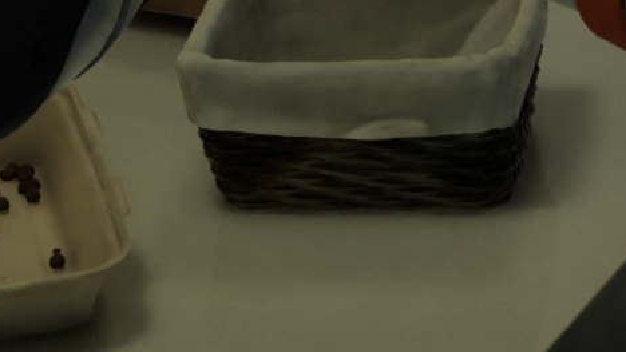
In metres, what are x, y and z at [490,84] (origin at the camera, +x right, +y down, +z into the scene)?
(0.092, -0.047, 1.653)

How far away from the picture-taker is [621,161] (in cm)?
173.4

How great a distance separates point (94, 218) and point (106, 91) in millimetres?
222

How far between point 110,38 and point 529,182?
1.971ft

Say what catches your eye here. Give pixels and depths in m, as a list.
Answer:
- dark basket (353, 48): 1.800 m

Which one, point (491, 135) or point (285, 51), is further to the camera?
point (285, 51)

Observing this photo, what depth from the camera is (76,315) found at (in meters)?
1.608

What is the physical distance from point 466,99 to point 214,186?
0.166 metres

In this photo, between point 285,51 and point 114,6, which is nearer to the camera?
point 114,6

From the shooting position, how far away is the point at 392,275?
1.641 metres

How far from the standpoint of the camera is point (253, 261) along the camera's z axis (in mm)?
1665

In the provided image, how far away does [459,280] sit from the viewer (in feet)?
5.348

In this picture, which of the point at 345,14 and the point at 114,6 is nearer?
the point at 114,6

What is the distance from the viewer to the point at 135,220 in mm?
1717

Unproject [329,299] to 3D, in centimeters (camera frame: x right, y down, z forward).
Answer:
(0.9, 6.3, 162.3)

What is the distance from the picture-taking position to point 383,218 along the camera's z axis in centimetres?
169.6

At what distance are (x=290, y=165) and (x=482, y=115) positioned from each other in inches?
4.28

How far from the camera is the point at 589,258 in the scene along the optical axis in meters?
1.639
